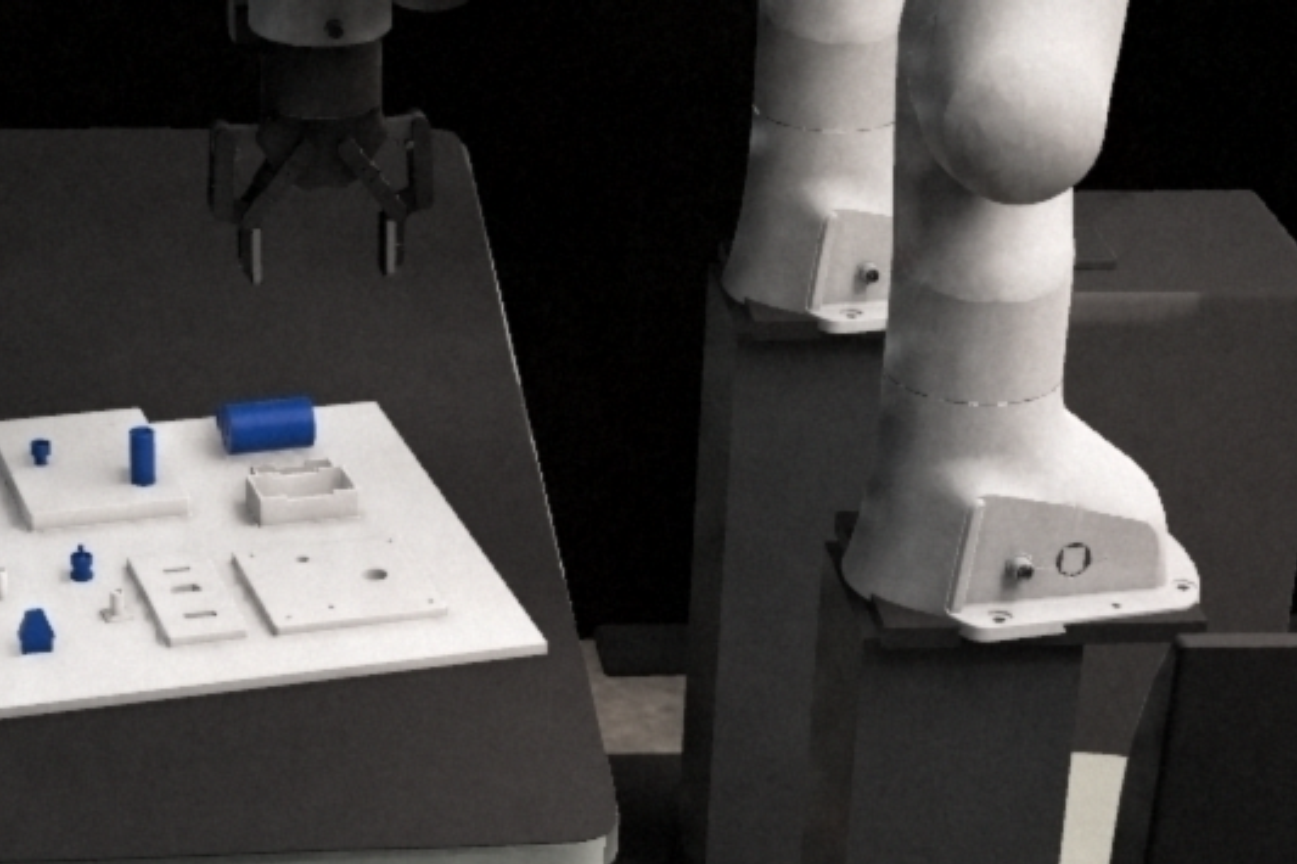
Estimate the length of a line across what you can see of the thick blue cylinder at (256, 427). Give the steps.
True size ≈ 6.3 cm
Edge pixels: (221, 431), (315, 421)
Size in the image = √((315 - 221)² + (431 - 421)²) = 95 px
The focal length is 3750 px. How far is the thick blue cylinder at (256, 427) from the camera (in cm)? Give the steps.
Depth = focal length × true size / size in the image = 3750 × 6.3 / 95 = 248.7 cm
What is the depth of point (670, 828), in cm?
310.9
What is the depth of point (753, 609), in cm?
286.6
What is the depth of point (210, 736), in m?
2.173
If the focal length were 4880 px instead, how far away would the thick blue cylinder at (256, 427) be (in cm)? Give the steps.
Depth = focal length × true size / size in the image = 4880 × 6.3 / 95 = 323.6 cm
